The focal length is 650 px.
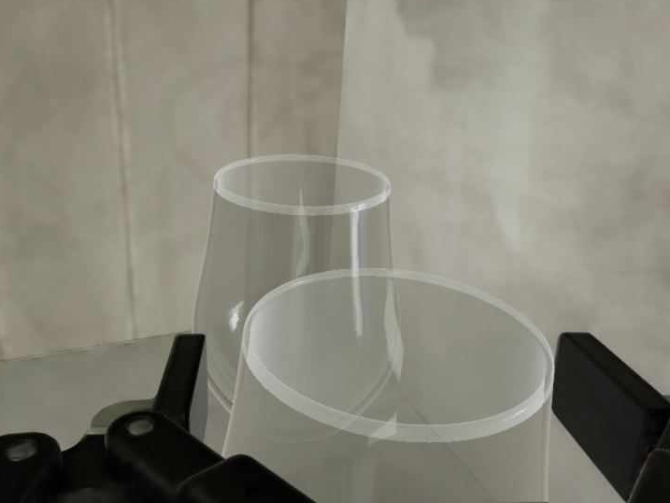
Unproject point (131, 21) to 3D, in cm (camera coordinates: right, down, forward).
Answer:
(-8.9, -10.0, 27.7)

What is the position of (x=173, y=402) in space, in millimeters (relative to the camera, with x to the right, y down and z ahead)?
(-31, 29, 121)

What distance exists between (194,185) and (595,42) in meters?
0.195

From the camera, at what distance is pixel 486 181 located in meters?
0.236

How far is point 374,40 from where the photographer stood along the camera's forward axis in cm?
29.7

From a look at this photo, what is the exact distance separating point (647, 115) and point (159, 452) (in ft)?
0.478

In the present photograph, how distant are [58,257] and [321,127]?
0.480 ft

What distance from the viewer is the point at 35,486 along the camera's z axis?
95 millimetres

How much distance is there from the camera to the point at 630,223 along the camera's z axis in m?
0.183

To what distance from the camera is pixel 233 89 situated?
1.012ft

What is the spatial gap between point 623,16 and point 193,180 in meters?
0.203

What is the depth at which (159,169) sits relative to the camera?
30.8 cm

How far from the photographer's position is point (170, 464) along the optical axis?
0.324 ft

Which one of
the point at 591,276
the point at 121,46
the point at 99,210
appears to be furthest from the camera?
the point at 99,210

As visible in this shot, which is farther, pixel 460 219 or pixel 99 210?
pixel 99 210

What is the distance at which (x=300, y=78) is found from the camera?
32.1 centimetres

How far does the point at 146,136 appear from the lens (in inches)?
11.78

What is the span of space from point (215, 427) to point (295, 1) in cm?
19.8

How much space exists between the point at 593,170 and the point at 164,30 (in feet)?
0.627

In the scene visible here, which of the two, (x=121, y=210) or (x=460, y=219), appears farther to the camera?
(x=121, y=210)

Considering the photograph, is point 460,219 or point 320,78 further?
point 320,78

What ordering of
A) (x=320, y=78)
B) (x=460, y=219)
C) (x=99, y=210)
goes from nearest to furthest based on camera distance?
1. (x=460, y=219)
2. (x=99, y=210)
3. (x=320, y=78)

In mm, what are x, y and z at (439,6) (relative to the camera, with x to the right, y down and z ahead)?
(39, -92, 249)
